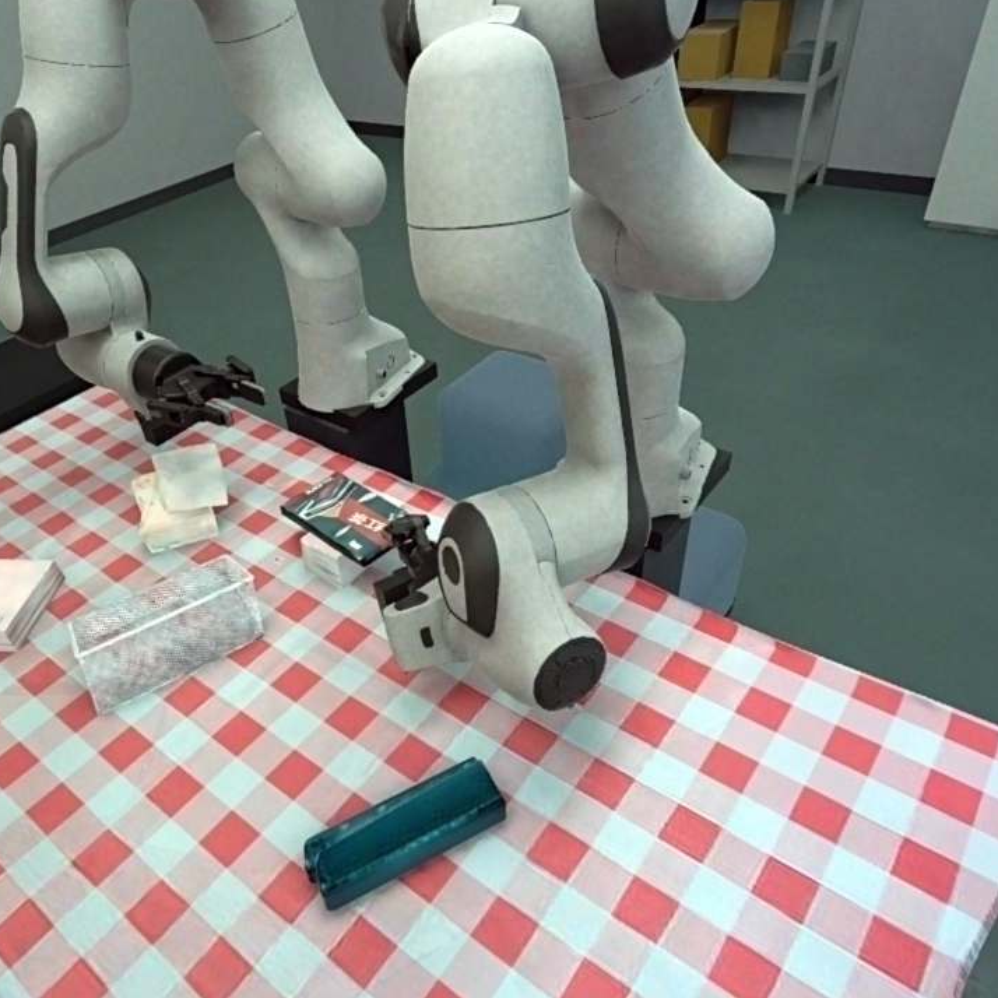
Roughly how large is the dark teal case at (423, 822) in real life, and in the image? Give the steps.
Actual size ≈ 17.7 cm
Edges: (309, 880), (497, 786)
Apparent size = √((497 - 309)² + (880 - 786)²) = 210 px
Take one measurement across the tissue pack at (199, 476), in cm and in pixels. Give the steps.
Actual size ≈ 8.5 cm
Edges: (159, 484), (223, 472)
Apparent size = √((223 - 159)² + (484 - 472)²) = 65 px
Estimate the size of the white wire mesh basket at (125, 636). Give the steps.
Actual size ≈ 20.9 cm
Edges: (82, 669), (255, 594)
Apparent size = √((255 - 82)² + (669 - 594)²) = 189 px
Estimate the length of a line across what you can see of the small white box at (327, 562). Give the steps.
Actual size ≈ 7.5 cm
Edges: (302, 547), (354, 578)
Apparent size = √((354 - 302)² + (578 - 547)²) = 61 px
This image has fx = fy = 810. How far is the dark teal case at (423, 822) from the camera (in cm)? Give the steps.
Distance from the camera = focal length · actual size / apparent size = 810 · 17.7 / 210 = 68.3 cm
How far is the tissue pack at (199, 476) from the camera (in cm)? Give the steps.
Distance from the camera = focal length · actual size / apparent size = 810 · 8.5 / 65 = 105.9 cm
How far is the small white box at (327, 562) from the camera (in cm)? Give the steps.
Distance from the camera = focal length · actual size / apparent size = 810 · 7.5 / 61 = 99.6 cm
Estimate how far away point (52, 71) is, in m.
0.845
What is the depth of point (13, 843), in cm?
73.8
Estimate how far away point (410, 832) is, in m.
0.674
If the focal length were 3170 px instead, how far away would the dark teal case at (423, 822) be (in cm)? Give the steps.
Distance from the camera = focal length · actual size / apparent size = 3170 · 17.7 / 210 = 267.2 cm
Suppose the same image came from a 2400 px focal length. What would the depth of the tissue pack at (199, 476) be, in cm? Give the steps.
Distance from the camera = focal length · actual size / apparent size = 2400 · 8.5 / 65 = 313.8 cm
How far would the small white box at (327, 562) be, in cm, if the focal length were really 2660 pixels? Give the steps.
Distance from the camera = focal length · actual size / apparent size = 2660 · 7.5 / 61 = 327.0 cm
